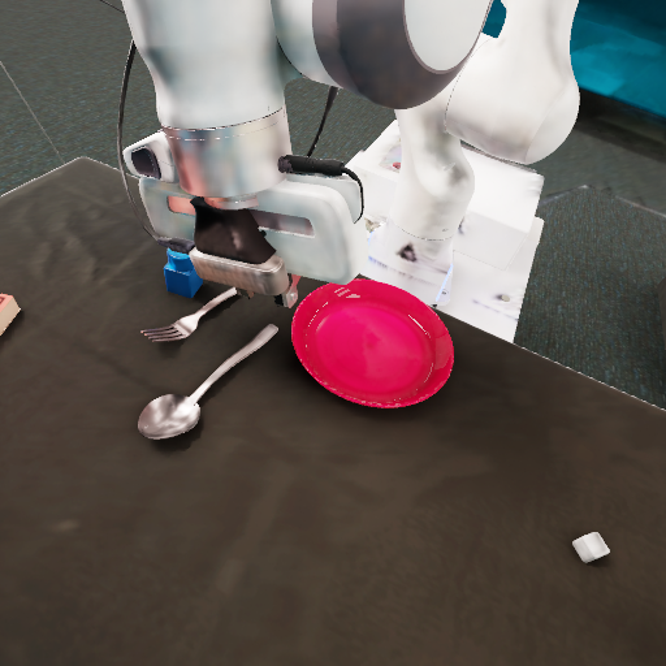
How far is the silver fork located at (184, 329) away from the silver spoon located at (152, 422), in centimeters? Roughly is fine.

12 cm.

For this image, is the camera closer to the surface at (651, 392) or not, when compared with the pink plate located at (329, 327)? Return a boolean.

False

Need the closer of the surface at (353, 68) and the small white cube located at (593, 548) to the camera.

The surface at (353, 68).

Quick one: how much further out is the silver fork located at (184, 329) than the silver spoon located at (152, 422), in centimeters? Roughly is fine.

8 cm.

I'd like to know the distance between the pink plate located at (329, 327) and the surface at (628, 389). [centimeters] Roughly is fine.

120 cm.

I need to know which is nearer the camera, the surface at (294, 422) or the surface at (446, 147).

The surface at (294, 422).

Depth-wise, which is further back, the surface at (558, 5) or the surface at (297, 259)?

The surface at (558, 5).

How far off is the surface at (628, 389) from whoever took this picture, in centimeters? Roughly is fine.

131 cm.

